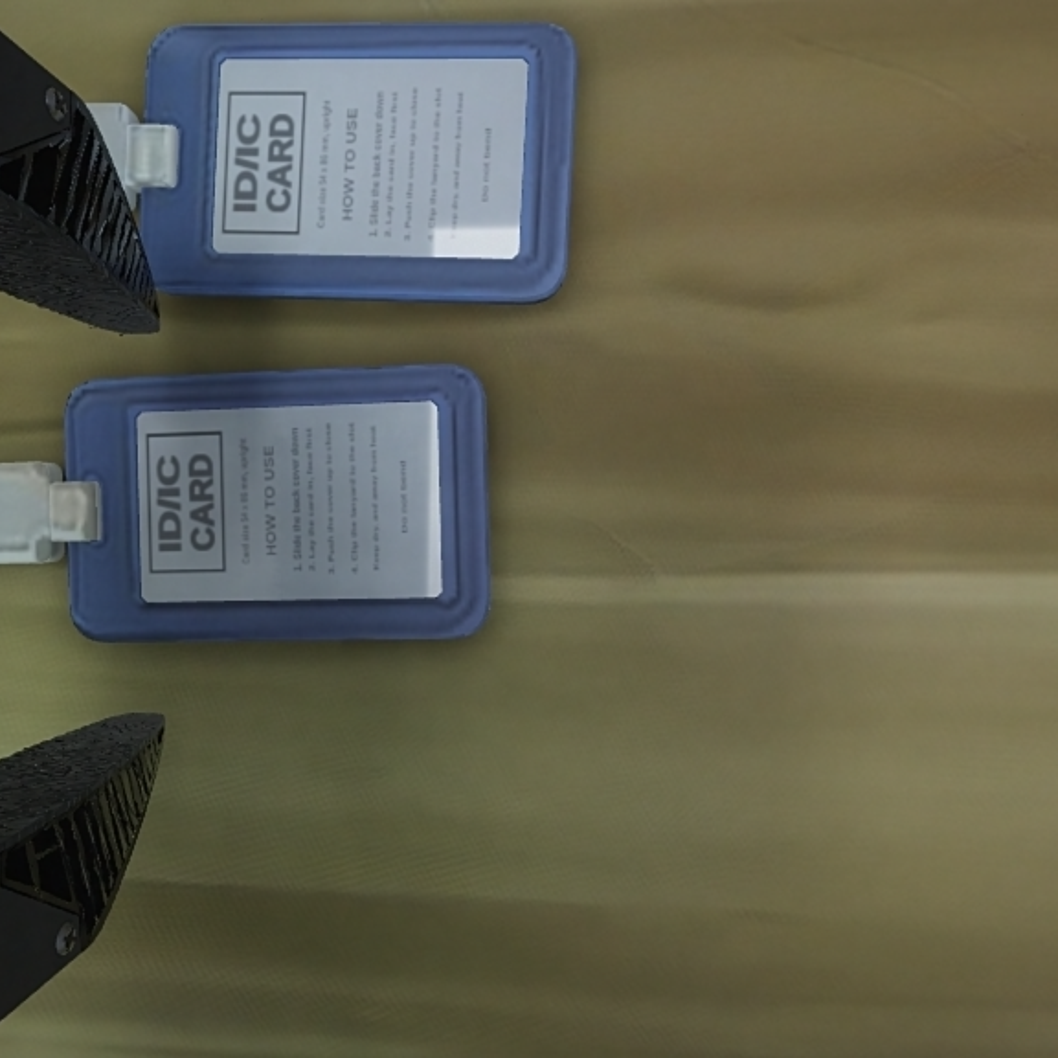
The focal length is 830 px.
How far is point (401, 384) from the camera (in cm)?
20.8
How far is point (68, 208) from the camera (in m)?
0.135
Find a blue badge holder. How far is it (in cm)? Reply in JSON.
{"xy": [263, 509], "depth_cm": 21.3}
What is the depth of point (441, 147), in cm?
20.7
